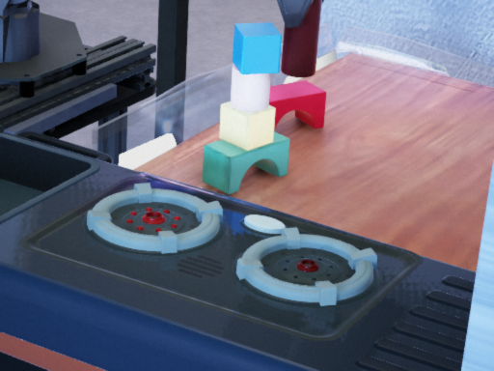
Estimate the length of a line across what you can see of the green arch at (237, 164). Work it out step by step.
True span ≈ 6.8 cm
Endpoints: (202, 170), (288, 157)
Span in the image = √((288 - 202)² + (170 - 157)²) = 87 px
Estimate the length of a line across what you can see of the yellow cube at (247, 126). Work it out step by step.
True span ≈ 4.0 cm
Endpoints: (220, 124), (273, 128)
Span in the image = √((273 - 220)² + (128 - 124)²) = 53 px
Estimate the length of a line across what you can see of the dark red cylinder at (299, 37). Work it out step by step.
True span ≈ 2.7 cm
Endpoints: (283, 36), (318, 39)
Span in the image = √((318 - 283)² + (39 - 36)²) = 35 px
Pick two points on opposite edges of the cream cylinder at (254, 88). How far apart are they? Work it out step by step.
True span ≈ 2.8 cm
Endpoints: (231, 87), (270, 89)
Span in the image = √((270 - 231)² + (89 - 87)²) = 39 px
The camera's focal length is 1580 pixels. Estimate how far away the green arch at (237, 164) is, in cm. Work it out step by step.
Depth = focal length × true span / span in the image = 1580 × 6.8 / 87 = 123.5 cm
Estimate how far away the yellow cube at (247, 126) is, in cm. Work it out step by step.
Depth = focal length × true span / span in the image = 1580 × 4.0 / 53 = 119.2 cm
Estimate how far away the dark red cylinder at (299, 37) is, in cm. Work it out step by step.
Depth = focal length × true span / span in the image = 1580 × 2.7 / 35 = 121.9 cm
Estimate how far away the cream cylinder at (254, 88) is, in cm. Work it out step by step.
Depth = focal length × true span / span in the image = 1580 × 2.8 / 39 = 113.4 cm
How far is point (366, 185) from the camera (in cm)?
119.5
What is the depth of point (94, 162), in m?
1.10
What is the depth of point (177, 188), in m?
1.07
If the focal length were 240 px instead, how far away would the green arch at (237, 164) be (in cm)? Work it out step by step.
Depth = focal length × true span / span in the image = 240 × 6.8 / 87 = 18.8 cm
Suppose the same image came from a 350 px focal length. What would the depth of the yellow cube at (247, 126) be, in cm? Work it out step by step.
Depth = focal length × true span / span in the image = 350 × 4.0 / 53 = 26.4 cm
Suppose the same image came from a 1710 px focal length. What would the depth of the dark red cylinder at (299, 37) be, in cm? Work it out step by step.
Depth = focal length × true span / span in the image = 1710 × 2.7 / 35 = 131.9 cm
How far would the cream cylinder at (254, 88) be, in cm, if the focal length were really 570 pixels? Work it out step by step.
Depth = focal length × true span / span in the image = 570 × 2.8 / 39 = 40.9 cm
